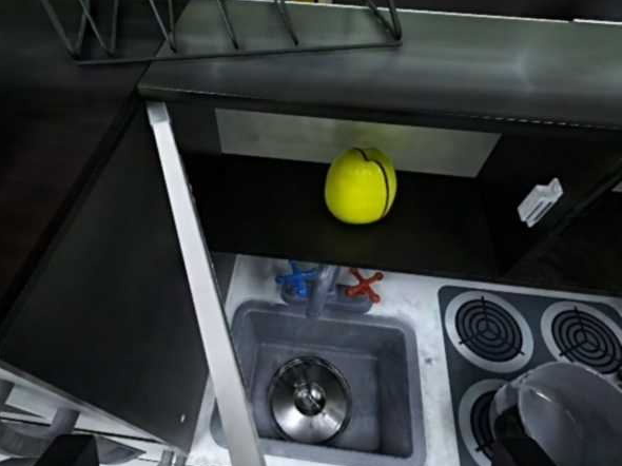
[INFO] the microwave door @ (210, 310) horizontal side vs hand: left
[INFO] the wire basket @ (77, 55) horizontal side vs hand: left
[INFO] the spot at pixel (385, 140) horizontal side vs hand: right
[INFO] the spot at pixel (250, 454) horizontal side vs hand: left
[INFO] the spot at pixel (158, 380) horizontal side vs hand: left
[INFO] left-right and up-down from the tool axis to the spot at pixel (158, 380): 4 in to the left, 4 in down
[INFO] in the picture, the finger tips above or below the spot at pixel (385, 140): below
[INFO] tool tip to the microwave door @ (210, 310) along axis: 2 in
